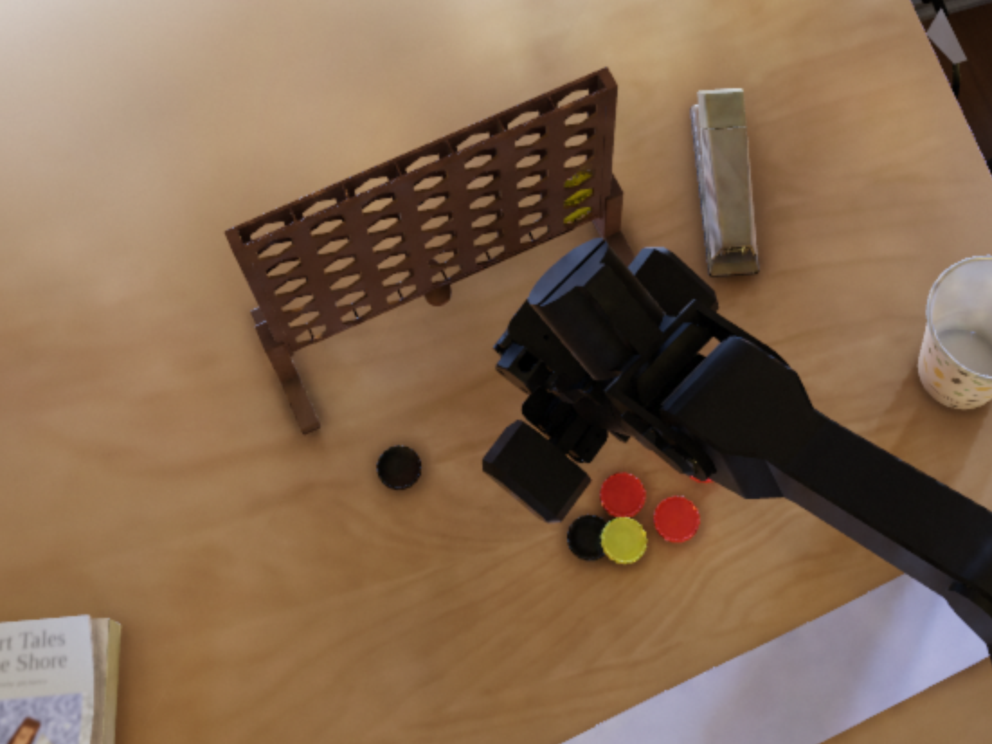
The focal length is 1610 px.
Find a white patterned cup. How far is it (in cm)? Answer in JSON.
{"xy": [978, 361], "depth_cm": 116.1}
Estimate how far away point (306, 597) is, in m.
1.12
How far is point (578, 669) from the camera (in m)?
1.09
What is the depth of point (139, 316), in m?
1.21
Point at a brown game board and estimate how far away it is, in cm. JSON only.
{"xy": [456, 184], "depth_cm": 101.9}
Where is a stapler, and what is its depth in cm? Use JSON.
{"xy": [717, 110], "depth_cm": 119.6}
